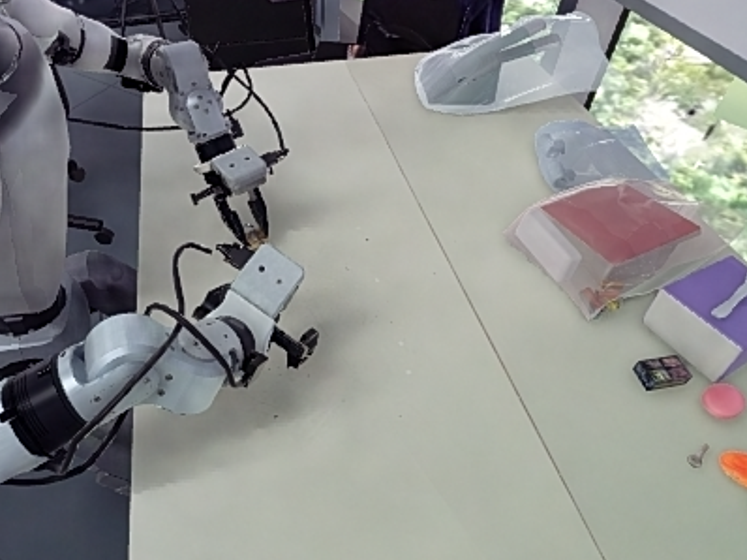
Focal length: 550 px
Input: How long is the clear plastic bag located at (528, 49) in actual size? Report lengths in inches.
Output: 13.0 in
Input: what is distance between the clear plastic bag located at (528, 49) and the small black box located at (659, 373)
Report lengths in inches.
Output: 23.4 in
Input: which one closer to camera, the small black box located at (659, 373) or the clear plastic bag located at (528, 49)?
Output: The small black box
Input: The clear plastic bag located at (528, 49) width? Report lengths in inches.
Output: 5.5 in
